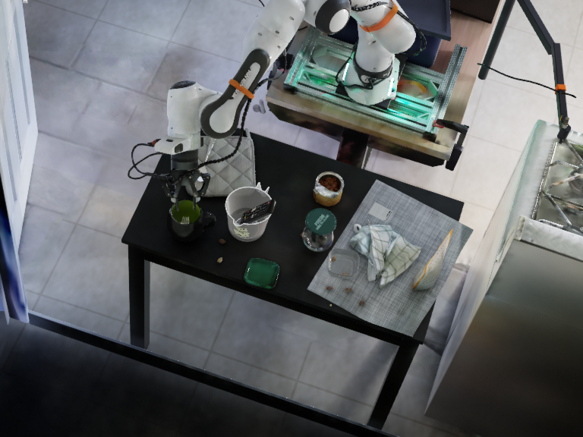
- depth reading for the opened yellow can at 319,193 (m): 3.47
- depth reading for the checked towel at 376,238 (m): 3.41
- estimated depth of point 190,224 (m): 3.30
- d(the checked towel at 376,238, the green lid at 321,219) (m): 0.18
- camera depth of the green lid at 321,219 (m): 3.34
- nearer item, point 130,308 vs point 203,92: point 203,92
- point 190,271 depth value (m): 3.42
